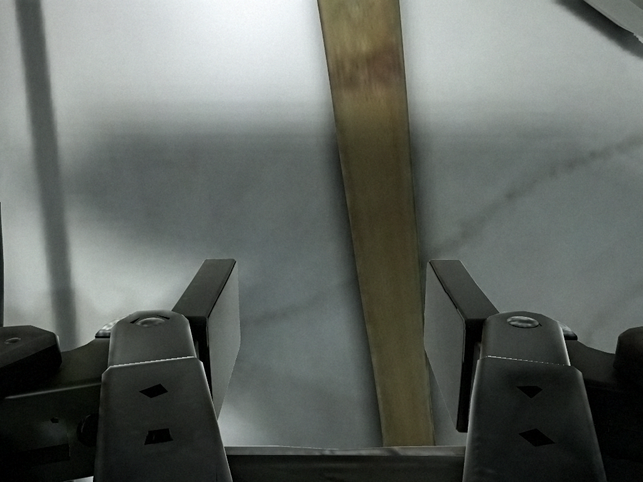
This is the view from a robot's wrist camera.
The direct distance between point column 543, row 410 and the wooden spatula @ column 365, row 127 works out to 15 cm.
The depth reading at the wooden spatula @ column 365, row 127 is 20 cm.
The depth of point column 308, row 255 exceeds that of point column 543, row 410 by 16 cm.
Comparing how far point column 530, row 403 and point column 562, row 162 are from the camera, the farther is point column 562, row 162.
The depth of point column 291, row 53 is 20 cm.
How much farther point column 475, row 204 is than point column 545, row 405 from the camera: 15 cm.
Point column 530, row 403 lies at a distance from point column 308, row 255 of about 16 cm.
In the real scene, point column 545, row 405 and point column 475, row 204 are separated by 16 cm, point to point.
